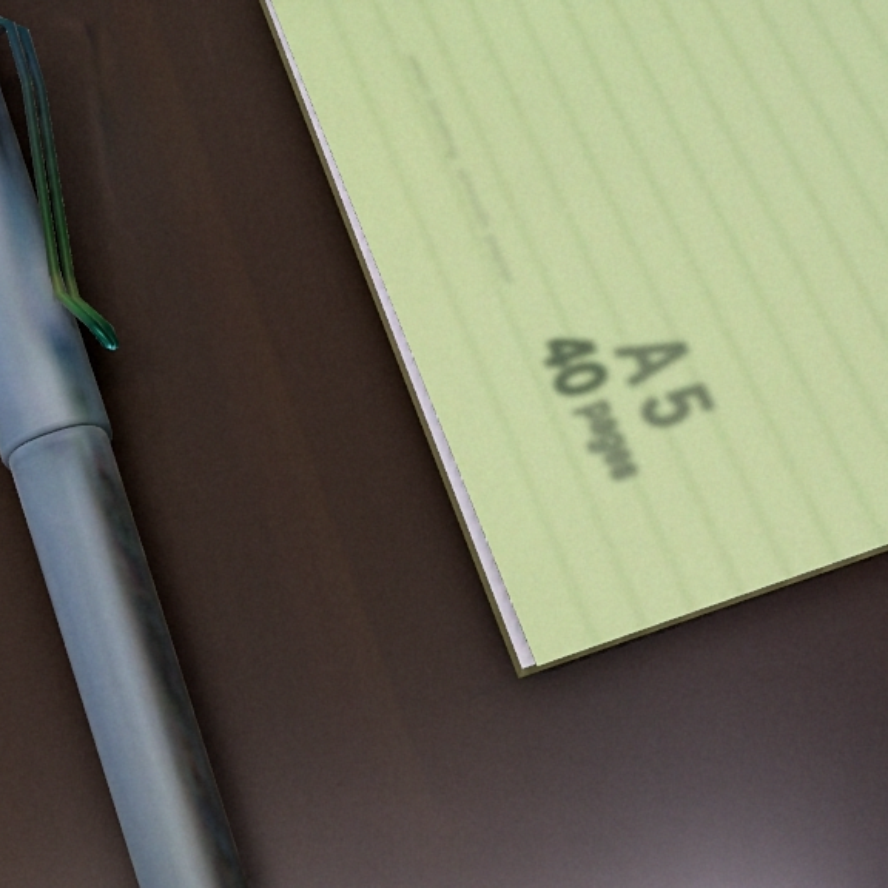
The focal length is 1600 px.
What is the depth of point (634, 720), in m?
0.18
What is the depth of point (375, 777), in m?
0.18
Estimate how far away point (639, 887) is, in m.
0.17
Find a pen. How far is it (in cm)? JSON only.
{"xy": [107, 565], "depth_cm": 17.8}
